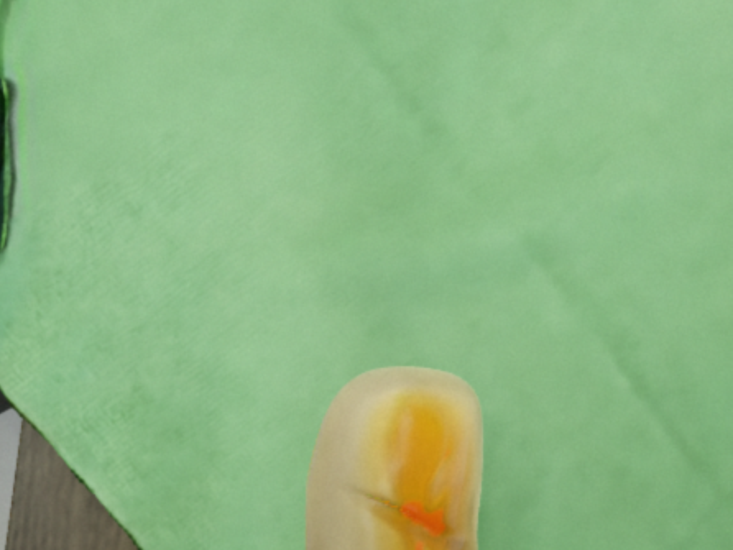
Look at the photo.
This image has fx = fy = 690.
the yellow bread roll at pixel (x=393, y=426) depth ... 120 millimeters.
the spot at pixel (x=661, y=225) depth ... 202 millimeters.
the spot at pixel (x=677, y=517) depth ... 209 millimeters.
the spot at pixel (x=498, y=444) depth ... 209 millimeters.
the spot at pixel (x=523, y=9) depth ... 197 millimeters.
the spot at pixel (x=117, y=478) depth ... 211 millimeters.
